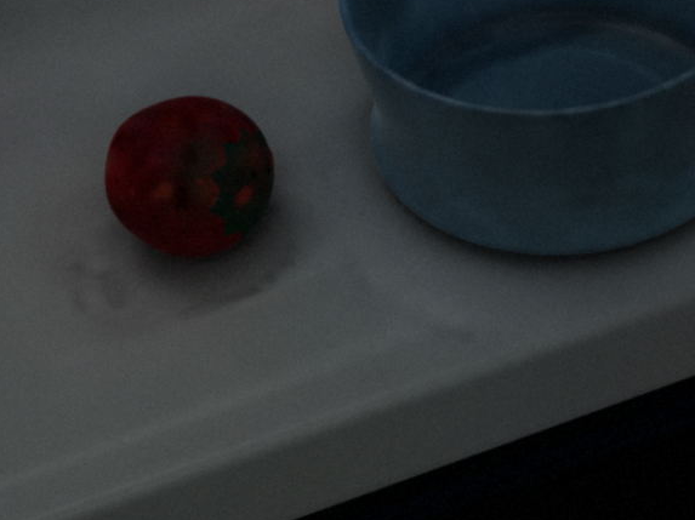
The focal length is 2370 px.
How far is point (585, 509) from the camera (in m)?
1.30
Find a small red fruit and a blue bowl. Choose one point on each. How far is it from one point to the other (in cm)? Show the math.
Small red fruit: pixel (216, 175), depth ≈ 64.4 cm
Blue bowl: pixel (525, 78), depth ≈ 69.5 cm
Gap in the image plane ≈ 9.8 cm
Depth gap = 69.5 - 64.4 = 5.1 cm
Straight-line distance = √(gap in the image plane² + depth gap²) = √(9.8² + 5.1²) = 11.0 cm
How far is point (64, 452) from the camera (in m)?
0.62
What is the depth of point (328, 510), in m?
1.13
